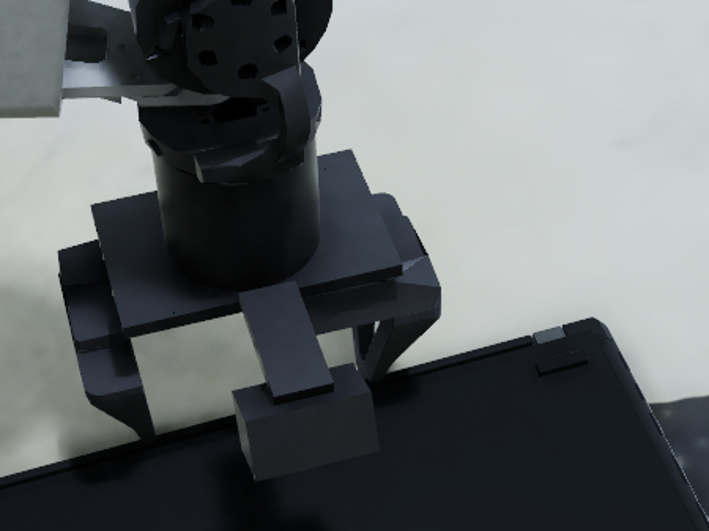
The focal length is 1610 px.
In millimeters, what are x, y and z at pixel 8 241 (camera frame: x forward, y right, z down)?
(716, -154, -11)

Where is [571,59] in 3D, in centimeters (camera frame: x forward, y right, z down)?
(78.9, 10.6, -10.1)

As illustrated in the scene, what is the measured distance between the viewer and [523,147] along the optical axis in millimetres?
753

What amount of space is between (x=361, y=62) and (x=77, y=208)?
16.0cm

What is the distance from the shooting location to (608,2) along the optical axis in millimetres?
814

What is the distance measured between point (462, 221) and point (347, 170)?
4.98 inches

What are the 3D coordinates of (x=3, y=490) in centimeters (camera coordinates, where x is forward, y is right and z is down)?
(61.8, -13.5, 8.7)

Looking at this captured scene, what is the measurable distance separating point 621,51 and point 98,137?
259mm

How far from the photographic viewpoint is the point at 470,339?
0.684m

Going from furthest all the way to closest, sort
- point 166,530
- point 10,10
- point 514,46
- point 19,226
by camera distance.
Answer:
point 514,46 → point 19,226 → point 166,530 → point 10,10

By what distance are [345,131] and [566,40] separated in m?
0.126

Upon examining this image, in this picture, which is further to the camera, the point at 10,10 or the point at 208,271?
the point at 208,271

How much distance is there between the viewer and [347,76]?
781mm

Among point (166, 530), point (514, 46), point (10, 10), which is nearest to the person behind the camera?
point (10, 10)

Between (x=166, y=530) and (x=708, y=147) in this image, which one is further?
(x=708, y=147)

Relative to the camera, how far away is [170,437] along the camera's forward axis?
63.4 cm

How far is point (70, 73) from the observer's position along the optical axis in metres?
0.506

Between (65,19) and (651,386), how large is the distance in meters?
0.312

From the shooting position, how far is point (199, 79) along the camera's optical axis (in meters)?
0.497

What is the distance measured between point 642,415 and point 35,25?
30.0cm

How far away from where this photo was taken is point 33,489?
61.8 cm

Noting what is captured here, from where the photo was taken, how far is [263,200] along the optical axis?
0.540 m

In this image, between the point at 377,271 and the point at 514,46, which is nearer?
the point at 377,271
